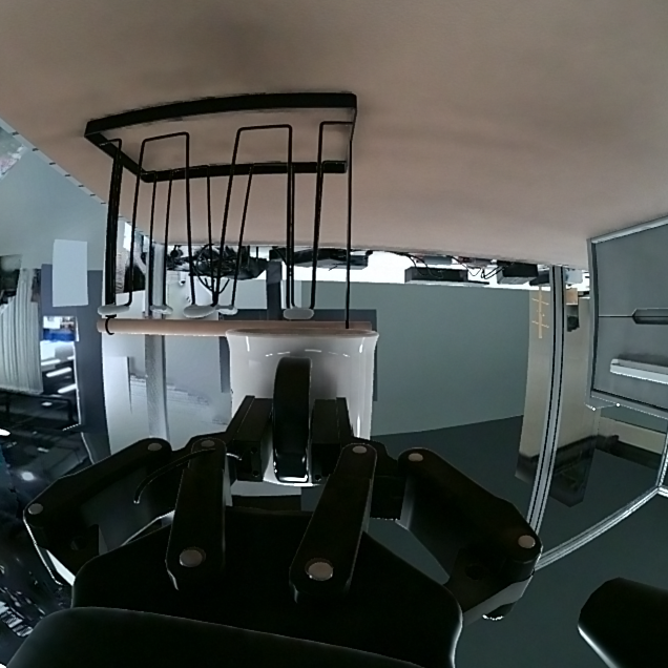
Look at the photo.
How far from the camera would you say the spot at <284, 324> is?
[A] 80 millimetres
[B] 151 millimetres
[C] 285 millimetres
=> C
The cup holder @ <213, 171> and the spot at <284, 324>: distance?
[A] 196 millimetres
[B] 298 millimetres
=> A
What's the length of the vector from the spot at <350, 384> to the spot at <130, 29>?
[A] 242 millimetres
[B] 423 millimetres
[C] 740 millimetres
=> A
